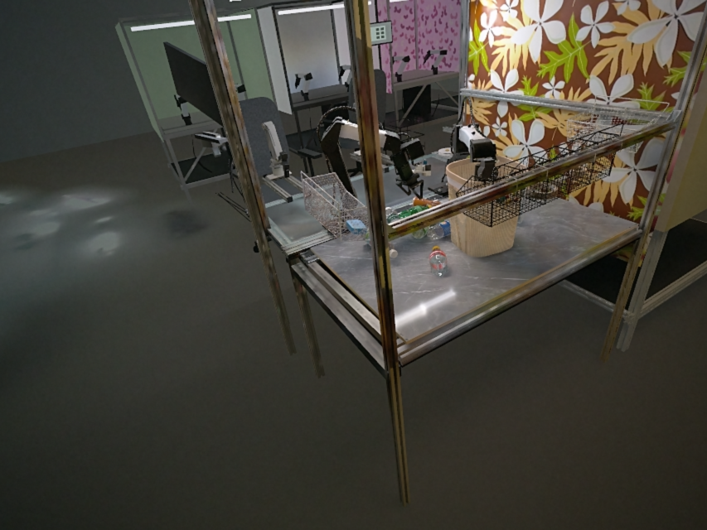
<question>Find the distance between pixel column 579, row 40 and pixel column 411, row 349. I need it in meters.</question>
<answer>1.36 metres</answer>
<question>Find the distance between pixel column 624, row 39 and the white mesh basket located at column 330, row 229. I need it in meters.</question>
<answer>1.25 metres</answer>
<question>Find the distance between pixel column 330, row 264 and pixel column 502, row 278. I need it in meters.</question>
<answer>0.63 metres</answer>
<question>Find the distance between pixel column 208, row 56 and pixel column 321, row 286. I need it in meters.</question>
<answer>0.92 metres</answer>
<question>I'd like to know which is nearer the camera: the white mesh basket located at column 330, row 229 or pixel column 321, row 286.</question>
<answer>the white mesh basket located at column 330, row 229</answer>
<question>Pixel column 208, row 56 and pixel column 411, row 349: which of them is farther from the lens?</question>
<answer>pixel column 208, row 56</answer>
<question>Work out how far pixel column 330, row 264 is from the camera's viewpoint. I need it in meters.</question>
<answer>1.53 metres</answer>
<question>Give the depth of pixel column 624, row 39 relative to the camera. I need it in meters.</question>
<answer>1.37 metres</answer>
